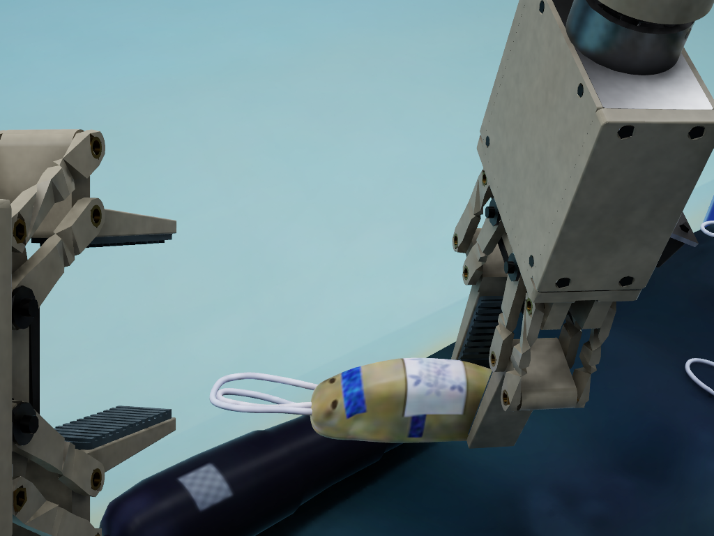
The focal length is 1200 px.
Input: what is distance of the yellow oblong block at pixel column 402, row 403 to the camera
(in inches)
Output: 19.3 inches
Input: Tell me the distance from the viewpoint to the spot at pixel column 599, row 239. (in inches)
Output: 15.3 inches
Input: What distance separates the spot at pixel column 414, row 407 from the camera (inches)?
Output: 19.4 inches
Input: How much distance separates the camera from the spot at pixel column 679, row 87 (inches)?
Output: 14.4 inches
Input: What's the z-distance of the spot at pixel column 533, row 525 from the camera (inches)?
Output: 24.0 inches
